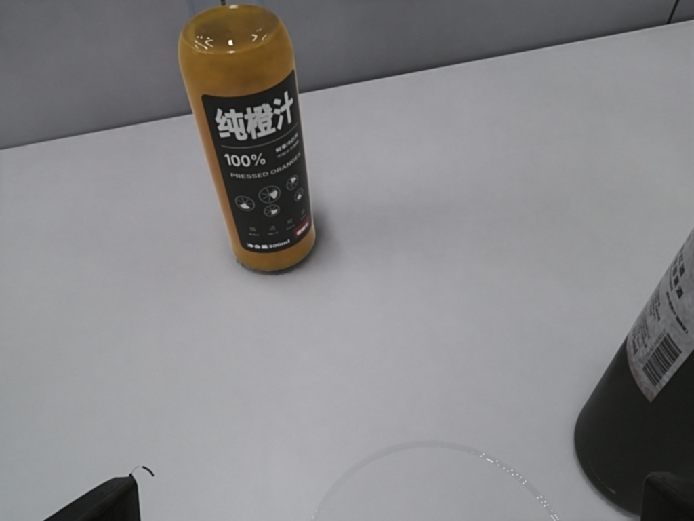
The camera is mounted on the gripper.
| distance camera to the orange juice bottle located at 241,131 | 26.3 cm |
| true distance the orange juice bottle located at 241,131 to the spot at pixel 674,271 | 18.6 cm |
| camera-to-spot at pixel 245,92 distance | 24.8 cm |
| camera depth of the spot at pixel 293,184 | 30.1 cm |
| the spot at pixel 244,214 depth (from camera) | 30.5 cm |
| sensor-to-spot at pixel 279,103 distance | 26.1 cm |
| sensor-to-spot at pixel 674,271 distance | 17.6 cm |
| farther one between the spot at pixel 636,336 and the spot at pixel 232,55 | The spot at pixel 232,55 |
